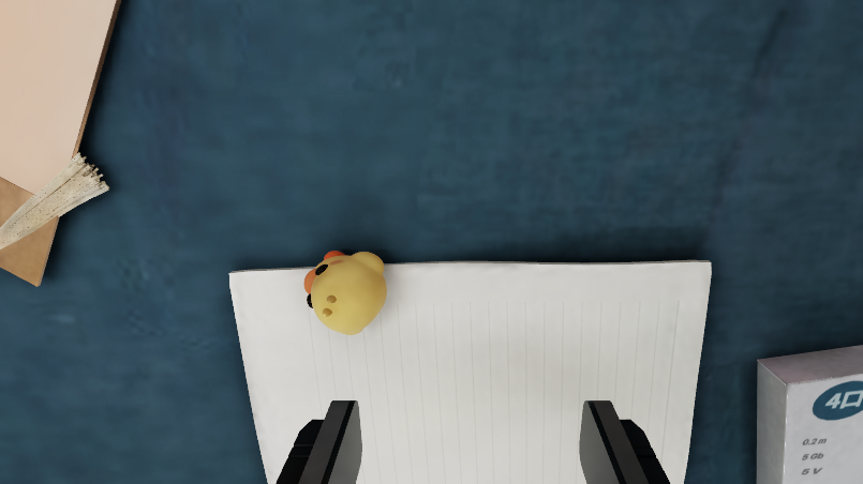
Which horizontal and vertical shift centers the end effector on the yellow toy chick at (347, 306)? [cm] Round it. 5 cm to the left, 1 cm up
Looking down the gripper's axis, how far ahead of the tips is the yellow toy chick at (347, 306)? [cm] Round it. 6 cm
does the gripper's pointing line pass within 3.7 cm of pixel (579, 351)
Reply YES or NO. NO
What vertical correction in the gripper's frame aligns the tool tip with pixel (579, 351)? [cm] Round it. 2 cm down
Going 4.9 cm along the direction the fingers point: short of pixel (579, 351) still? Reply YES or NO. YES
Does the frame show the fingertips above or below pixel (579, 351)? below
